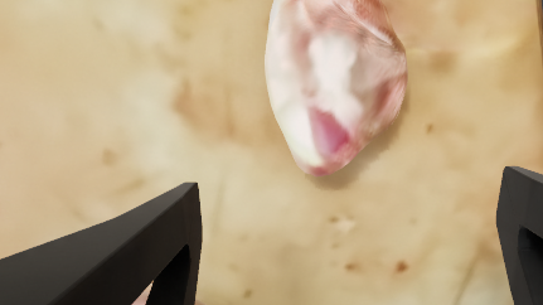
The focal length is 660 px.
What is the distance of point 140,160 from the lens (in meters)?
0.211

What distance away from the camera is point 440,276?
228mm

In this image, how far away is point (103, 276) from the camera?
0.083 m

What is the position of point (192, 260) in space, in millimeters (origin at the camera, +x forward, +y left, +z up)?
(132, 16, -21)

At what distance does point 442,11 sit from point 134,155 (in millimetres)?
104

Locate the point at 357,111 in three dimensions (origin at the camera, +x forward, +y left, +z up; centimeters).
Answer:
(17.7, -2.4, 1.1)

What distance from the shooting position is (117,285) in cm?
8.8

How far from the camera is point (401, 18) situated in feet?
0.597

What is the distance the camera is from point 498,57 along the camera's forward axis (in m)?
0.186

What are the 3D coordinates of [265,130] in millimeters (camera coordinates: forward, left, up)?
(203, 2, 7)

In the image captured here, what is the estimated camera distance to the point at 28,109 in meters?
0.204

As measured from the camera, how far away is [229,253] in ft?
0.747

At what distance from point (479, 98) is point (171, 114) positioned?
93 mm

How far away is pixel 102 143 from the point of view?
208 mm

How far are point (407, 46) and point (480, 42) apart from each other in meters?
0.021
